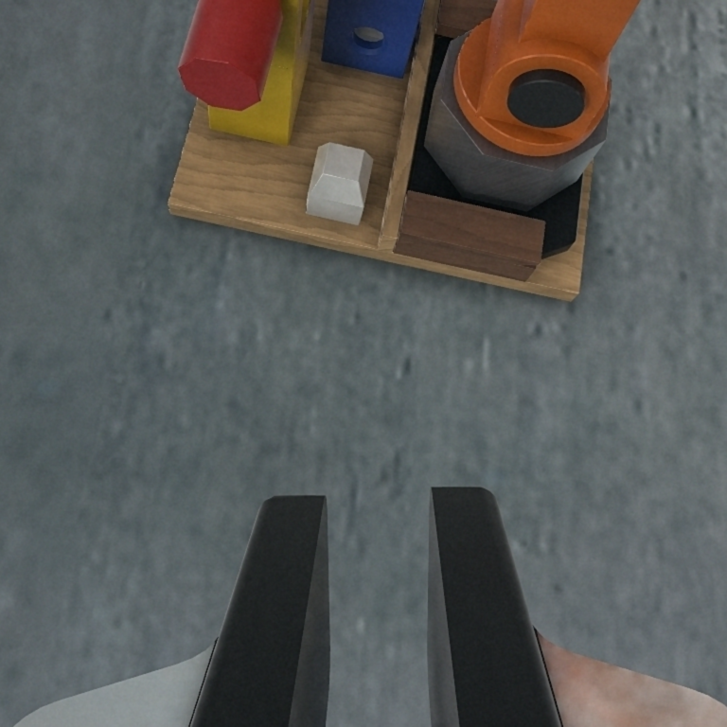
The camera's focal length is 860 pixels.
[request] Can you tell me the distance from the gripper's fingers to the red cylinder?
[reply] Roughly 106 mm
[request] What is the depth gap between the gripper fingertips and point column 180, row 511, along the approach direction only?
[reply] Roughly 98 mm
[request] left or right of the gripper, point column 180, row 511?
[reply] Left
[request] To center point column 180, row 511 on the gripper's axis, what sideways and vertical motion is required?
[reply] Left: 45 mm and down: 42 mm
